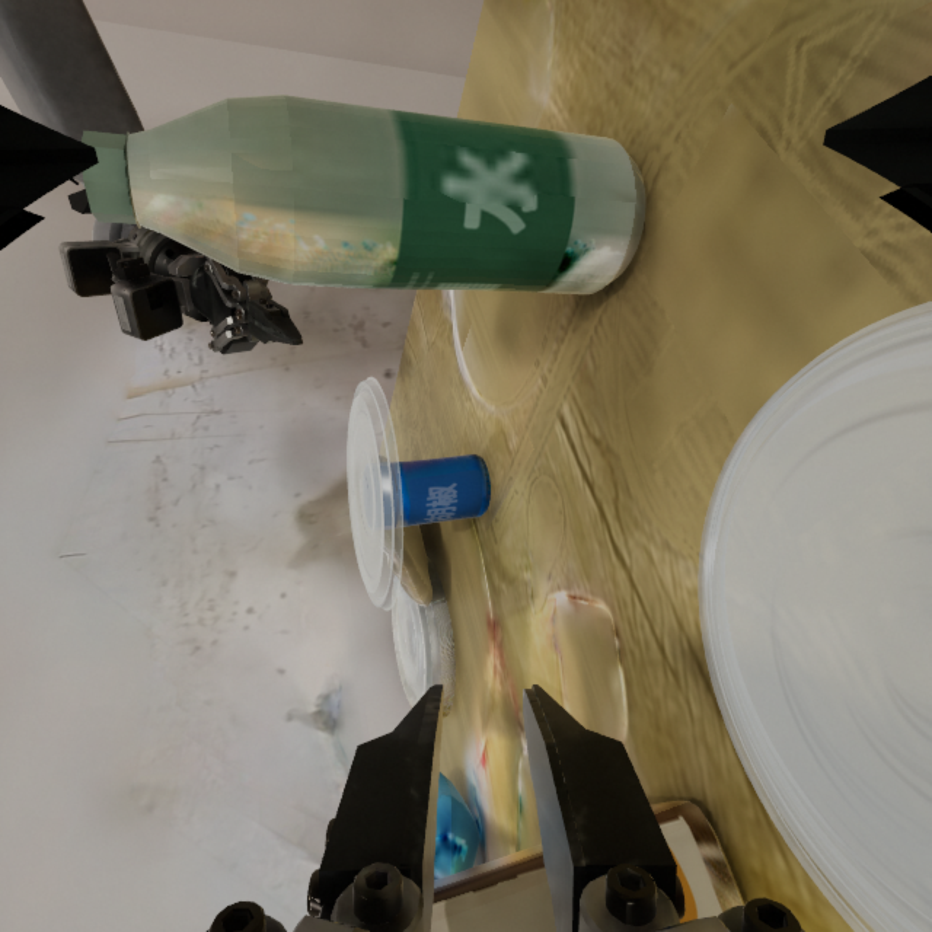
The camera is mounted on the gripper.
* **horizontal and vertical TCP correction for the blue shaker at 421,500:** 3cm to the left, then 0cm up
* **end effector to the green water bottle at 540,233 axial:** 9cm
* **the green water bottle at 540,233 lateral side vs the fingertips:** right
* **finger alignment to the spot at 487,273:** 0cm to the right, then 11cm up
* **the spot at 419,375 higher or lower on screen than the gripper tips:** higher
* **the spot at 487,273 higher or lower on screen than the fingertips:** higher
